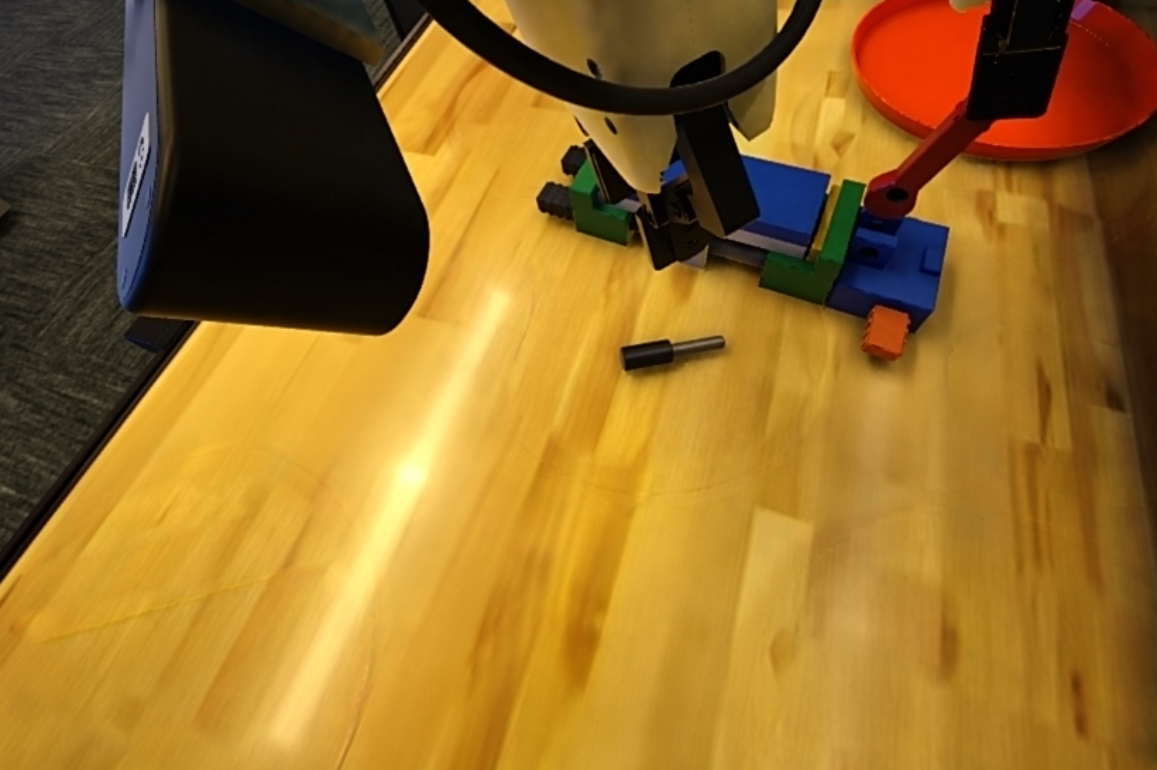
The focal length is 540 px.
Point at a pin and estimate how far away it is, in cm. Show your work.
Position in the image: (631, 358)
Edge pixels: (620, 359), (725, 340)
Span in pixels = √((725 - 620)² + (359 - 340)²) = 107 px
Actual span ≈ 7.8 cm
Distance from the camera = focal length · actual span / span in pixels = 540 · 7.8 / 107 = 39.4 cm
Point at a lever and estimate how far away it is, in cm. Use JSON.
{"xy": [927, 158], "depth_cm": 31.0}
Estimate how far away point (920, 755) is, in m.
0.268
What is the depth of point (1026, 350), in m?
0.369
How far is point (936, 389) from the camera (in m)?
0.361
